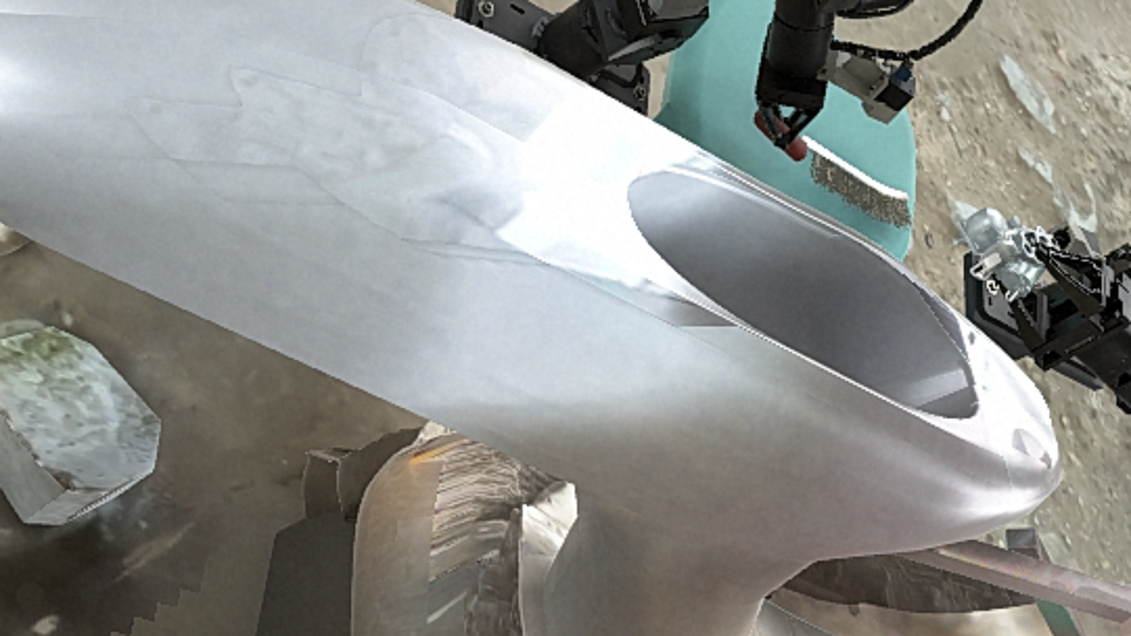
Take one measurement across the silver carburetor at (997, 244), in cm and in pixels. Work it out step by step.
True span ≈ 8.4 cm
Edge pixels: (962, 219), (1041, 275)
Span in pixels = √((1041 - 962)² + (275 - 219)²) = 97 px
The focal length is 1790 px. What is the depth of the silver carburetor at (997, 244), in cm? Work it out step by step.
Depth = focal length · true span / span in pixels = 1790 · 8.4 / 97 = 155.0 cm
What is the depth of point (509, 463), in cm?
139.2
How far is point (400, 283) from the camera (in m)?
0.94
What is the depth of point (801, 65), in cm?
165.1
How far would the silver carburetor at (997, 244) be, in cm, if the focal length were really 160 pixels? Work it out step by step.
Depth = focal length · true span / span in pixels = 160 · 8.4 / 97 = 13.9 cm
